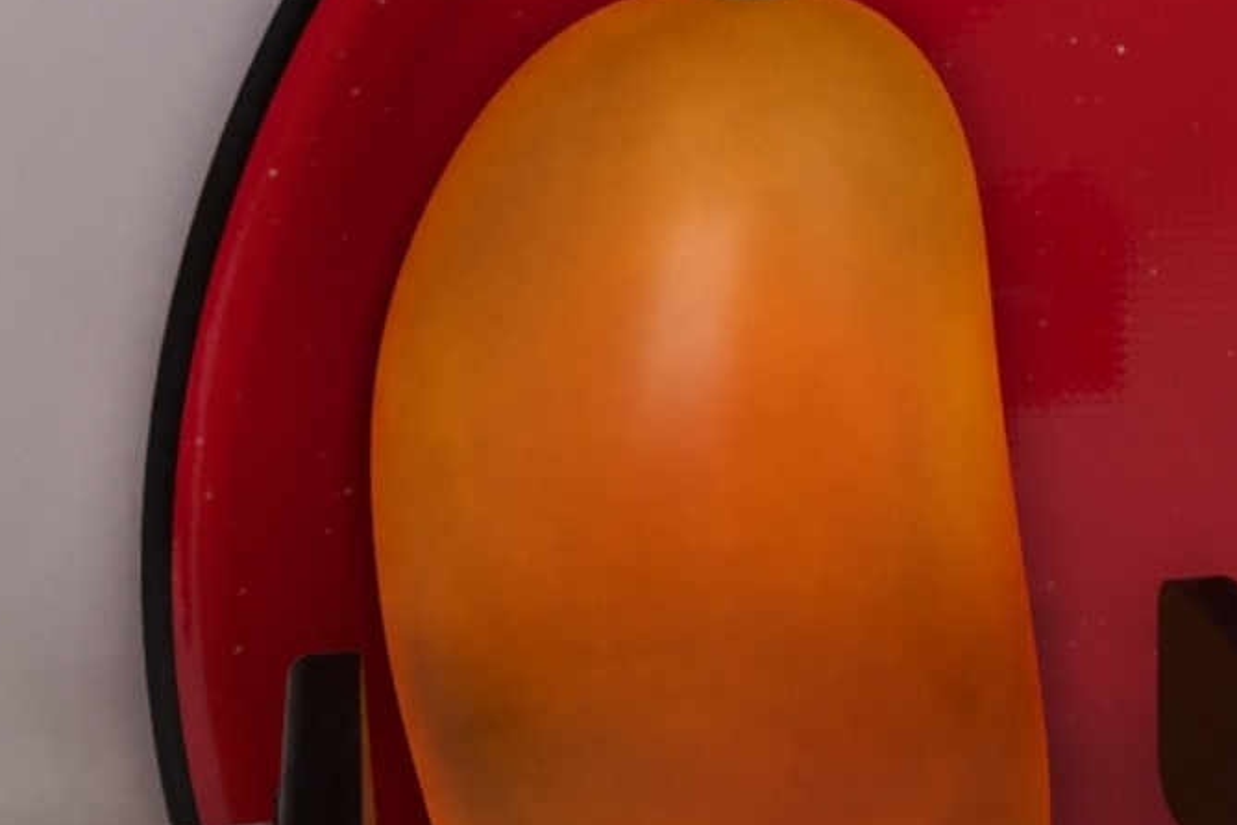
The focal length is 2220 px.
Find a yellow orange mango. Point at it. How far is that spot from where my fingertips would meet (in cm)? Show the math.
Where the fingertips would meet: pixel (750, 682), depth ~ 20.2 cm
Yellow orange mango: pixel (690, 783), depth ~ 18.7 cm
Forward = object depth - fingertip depth = 18.7 - 20.2 = -1.5 cm
Right of the fingertips ~ -0.7 cm
Down from the fingertips ~ 0.5 cm
Distance = sqrt(forward**2 + right**2 + down**2) = sqrt((-1.5)**2 + (-0.7)**2 + 0.5**2) = 1.7 cm
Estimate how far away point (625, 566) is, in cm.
18.4
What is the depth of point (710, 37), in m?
0.193
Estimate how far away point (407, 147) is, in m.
0.222
